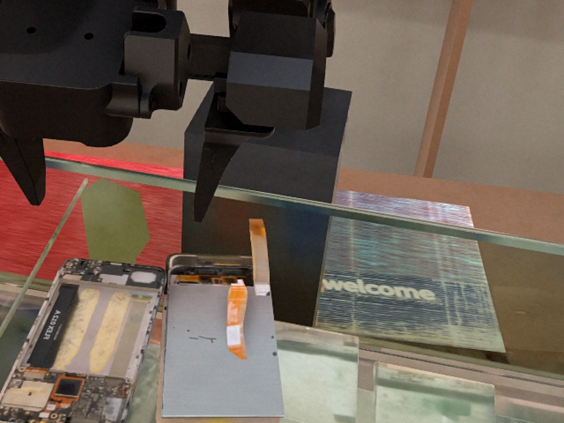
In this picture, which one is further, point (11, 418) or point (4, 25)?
point (11, 418)

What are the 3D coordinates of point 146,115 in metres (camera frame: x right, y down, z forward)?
(-0.046, -0.032, 0.266)

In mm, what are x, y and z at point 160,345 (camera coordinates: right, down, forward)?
(-73, 81, 472)

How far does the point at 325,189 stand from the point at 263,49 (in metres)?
0.400

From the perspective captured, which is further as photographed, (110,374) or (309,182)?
(309,182)

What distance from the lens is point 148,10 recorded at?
26.4cm

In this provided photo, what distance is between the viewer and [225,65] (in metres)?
0.335

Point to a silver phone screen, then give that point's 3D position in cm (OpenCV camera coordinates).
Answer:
[211, 366], at (-4.1, 9.0, 45.8)

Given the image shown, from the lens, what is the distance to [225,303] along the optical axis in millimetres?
505

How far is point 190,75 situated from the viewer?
0.340 metres

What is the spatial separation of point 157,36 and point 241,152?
0.447 meters

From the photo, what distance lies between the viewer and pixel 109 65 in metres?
0.262

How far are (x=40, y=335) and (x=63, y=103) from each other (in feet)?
0.773

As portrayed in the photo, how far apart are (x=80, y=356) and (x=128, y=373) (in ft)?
0.101

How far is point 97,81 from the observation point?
257mm

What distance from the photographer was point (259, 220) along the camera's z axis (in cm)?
58.1

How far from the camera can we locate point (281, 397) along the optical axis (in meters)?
0.444

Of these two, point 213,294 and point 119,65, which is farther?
point 213,294
